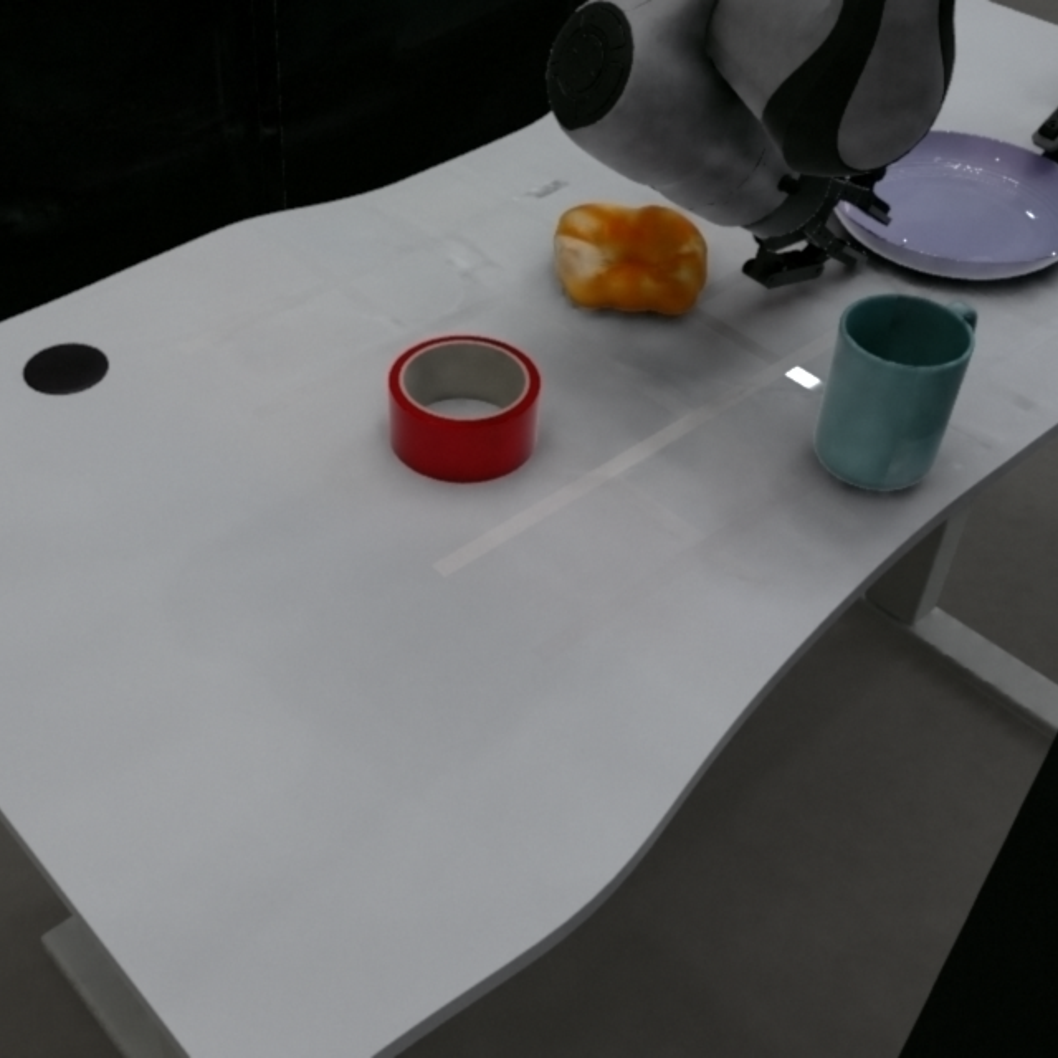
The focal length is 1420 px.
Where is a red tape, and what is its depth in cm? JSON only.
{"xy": [450, 361], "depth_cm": 92.2}
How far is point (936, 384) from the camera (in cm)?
81.0
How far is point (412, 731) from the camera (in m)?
0.740
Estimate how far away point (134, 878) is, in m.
0.676
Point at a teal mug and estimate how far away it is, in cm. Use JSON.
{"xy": [901, 379], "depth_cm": 80.8}
